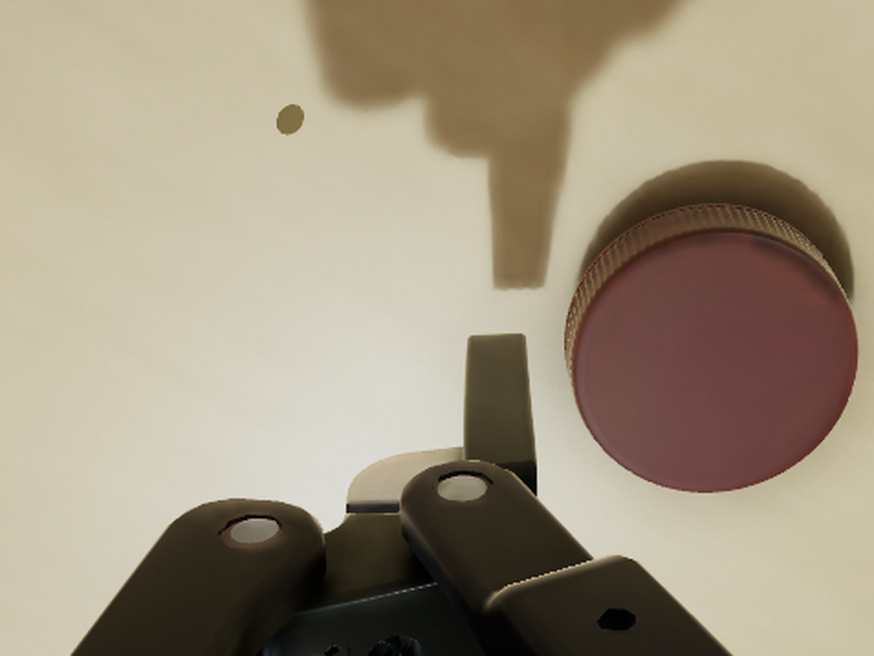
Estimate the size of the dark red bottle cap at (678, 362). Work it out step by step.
True span ≈ 3.9 cm
Edge pixels: (579, 413), (838, 283)
Span in pixels = √((838 - 579)² + (413 - 283)²) = 290 px
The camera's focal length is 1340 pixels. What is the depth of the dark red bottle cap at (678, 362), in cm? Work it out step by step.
Distance from the camera = focal length × true span / span in pixels = 1340 × 3.9 / 290 = 18.0 cm
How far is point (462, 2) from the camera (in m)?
0.174
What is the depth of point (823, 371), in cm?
18.5
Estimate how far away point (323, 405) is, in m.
0.197
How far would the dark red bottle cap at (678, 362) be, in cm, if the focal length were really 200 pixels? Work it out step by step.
Distance from the camera = focal length × true span / span in pixels = 200 × 3.9 / 290 = 2.7 cm
